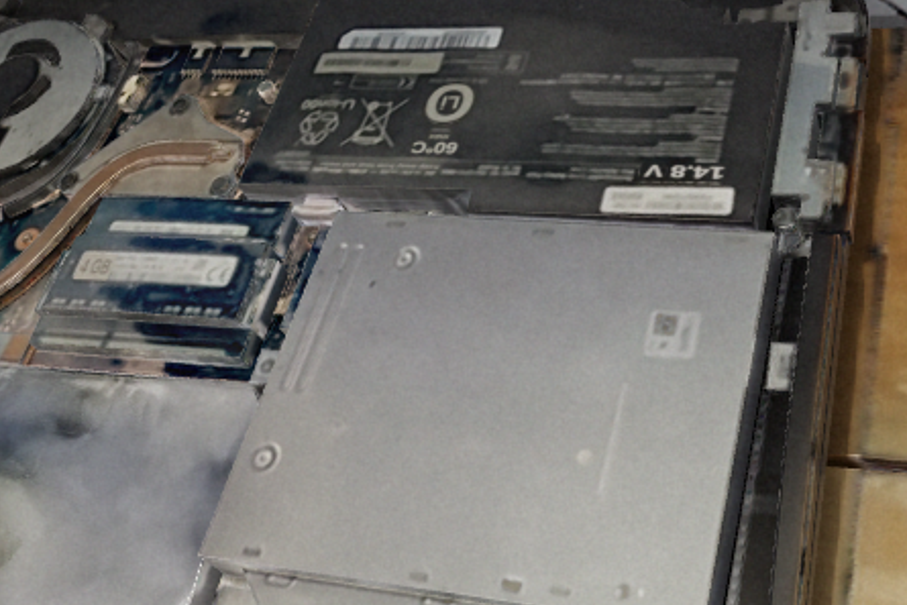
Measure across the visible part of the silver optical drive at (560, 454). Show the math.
Actual span ≈ 14.4 cm
Edge pixels: (244, 437), (819, 468)
Apparent span = √((819 - 244)² + (468 - 437)²) = 576 px
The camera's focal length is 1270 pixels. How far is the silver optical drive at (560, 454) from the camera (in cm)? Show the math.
Depth = focal length × actual span / apparent span = 1270 × 14.4 / 576 = 31.8 cm
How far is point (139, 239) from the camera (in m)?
0.371
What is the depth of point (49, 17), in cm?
45.6
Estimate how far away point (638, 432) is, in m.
0.298
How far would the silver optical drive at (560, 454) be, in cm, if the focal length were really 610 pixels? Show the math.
Depth = focal length × actual span / apparent span = 610 × 14.4 / 576 = 15.2 cm
